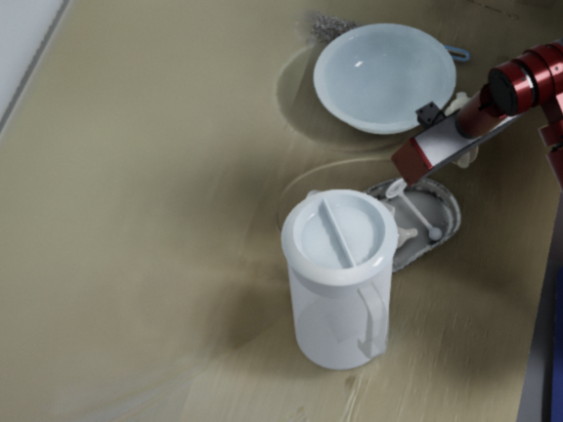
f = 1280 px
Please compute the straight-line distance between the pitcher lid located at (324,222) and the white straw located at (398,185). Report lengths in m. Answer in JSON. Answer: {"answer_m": 0.27}
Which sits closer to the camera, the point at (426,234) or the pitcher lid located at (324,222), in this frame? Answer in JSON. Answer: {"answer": "pitcher lid located at (324,222)"}
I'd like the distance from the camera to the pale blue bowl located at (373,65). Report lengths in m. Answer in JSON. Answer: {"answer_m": 1.89}
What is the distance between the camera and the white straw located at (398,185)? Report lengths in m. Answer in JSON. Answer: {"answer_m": 1.74}
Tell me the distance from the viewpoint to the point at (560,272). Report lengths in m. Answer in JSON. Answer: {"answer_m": 2.52}
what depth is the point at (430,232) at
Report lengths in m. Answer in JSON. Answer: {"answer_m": 1.71}
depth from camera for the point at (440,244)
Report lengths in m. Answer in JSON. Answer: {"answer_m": 1.69}
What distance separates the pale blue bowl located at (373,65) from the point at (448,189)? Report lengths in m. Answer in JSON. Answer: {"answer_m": 0.26}
